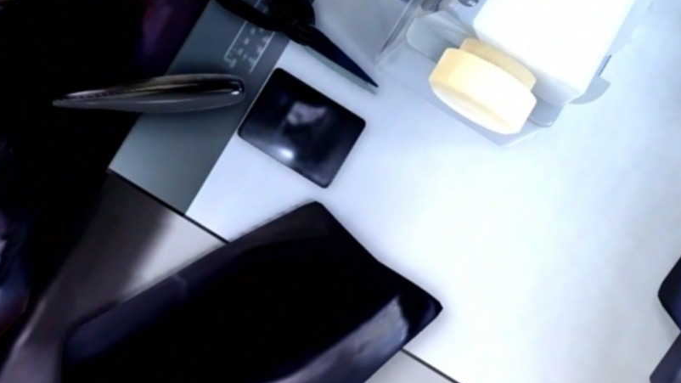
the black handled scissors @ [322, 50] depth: 2.04m
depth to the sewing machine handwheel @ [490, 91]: 1.84m
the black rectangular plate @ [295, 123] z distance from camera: 2.04m
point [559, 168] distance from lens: 2.07m
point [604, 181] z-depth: 2.07m
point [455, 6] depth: 1.83m
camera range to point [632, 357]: 2.06m
